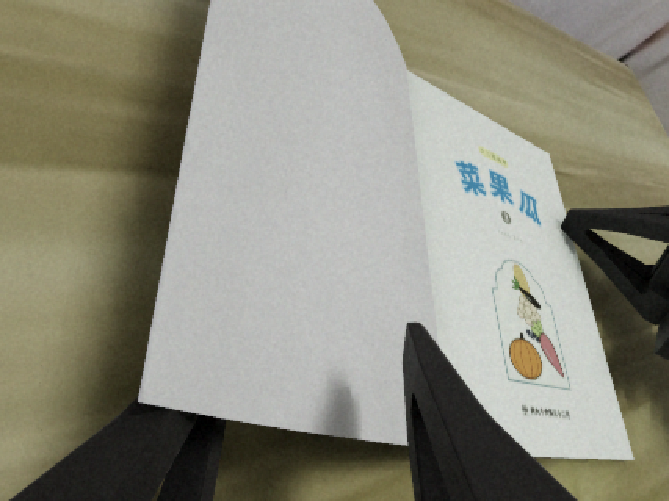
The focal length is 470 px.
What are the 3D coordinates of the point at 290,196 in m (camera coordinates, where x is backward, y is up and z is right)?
(-0.125, 0.014, -0.012)

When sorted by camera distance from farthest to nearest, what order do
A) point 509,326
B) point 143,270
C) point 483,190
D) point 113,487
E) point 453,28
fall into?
point 453,28 → point 483,190 → point 509,326 → point 143,270 → point 113,487

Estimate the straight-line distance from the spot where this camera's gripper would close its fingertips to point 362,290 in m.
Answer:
0.040

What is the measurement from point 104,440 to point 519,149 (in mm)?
310

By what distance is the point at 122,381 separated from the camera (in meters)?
0.130

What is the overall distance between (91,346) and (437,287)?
0.141m

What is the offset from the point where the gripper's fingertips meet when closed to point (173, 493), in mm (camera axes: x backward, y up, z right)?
(18, -26, -27)

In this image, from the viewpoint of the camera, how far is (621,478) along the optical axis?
0.245m

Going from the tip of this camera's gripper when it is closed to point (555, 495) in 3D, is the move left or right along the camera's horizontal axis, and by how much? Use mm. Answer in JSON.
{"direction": "right", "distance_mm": 31}

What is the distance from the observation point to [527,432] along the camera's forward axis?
0.209 meters

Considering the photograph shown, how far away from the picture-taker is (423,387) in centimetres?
8.4

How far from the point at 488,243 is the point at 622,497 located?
146mm

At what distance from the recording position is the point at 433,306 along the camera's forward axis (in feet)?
0.664

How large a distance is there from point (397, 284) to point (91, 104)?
11.9cm

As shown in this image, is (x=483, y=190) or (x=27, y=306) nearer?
(x=27, y=306)

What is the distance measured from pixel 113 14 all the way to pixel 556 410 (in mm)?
257

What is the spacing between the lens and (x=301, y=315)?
116 millimetres

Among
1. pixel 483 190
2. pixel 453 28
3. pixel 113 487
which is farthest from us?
pixel 453 28

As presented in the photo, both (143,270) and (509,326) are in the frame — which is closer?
(143,270)

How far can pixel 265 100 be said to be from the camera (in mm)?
124

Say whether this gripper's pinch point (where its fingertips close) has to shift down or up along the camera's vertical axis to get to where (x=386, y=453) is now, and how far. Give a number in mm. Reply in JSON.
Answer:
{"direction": "down", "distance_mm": 52}

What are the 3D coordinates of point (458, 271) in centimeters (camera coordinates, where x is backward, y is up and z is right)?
(-22.6, -1.0, 6.0)

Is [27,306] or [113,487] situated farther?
[27,306]

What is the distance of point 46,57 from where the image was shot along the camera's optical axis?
15.5 cm

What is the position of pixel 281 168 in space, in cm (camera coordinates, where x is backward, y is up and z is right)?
(-12.4, 2.1, -1.4)

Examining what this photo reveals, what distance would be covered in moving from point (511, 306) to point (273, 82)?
17.1 centimetres

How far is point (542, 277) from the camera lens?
269 mm
